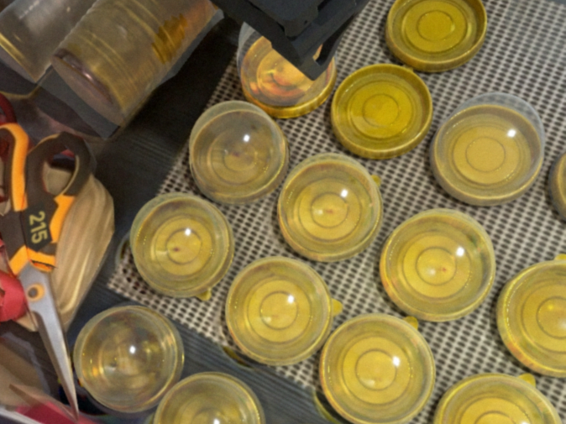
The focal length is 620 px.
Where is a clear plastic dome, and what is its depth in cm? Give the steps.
Position in the image: (510, 150)
Opposite edges: (452, 112), (529, 189)
Size in pixels = √((529 - 452)² + (189 - 112)²) = 109 px
Actual size ≈ 6.8 cm
Depth = focal length × actual size / size in pixels = 620 × 6.8 / 109 = 38.7 cm
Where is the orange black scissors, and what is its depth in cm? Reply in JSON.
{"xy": [28, 210], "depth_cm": 41.2}
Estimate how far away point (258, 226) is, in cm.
42.0
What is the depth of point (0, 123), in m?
0.434
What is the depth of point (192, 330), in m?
0.410
